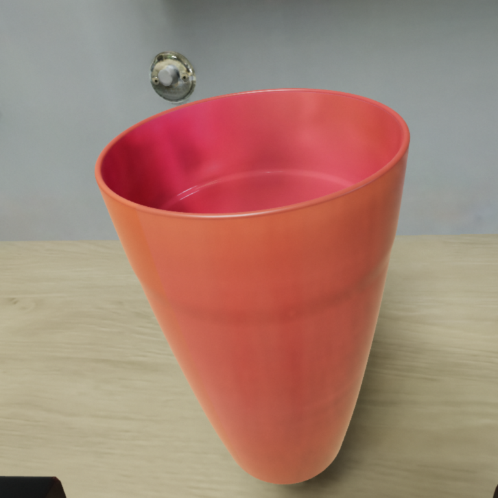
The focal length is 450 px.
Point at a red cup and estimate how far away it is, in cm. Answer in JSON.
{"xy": [237, 276], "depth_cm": 9.6}
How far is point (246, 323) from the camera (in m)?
0.11
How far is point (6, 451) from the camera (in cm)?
25.4
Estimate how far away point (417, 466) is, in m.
0.21
